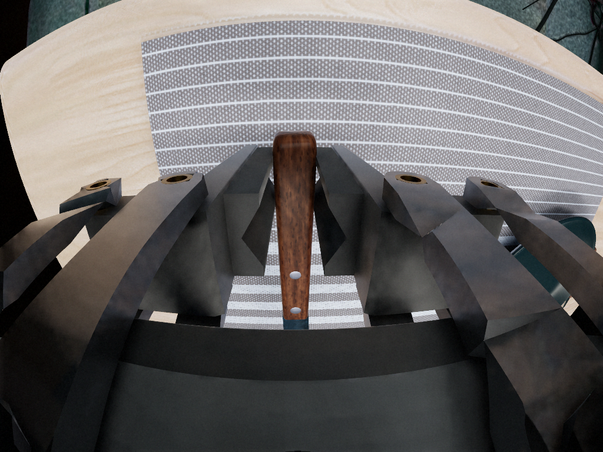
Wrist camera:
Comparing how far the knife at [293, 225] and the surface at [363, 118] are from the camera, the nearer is the knife at [293, 225].
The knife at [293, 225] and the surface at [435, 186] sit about seven centimetres from each other.
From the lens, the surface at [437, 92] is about fourteen centimetres away.
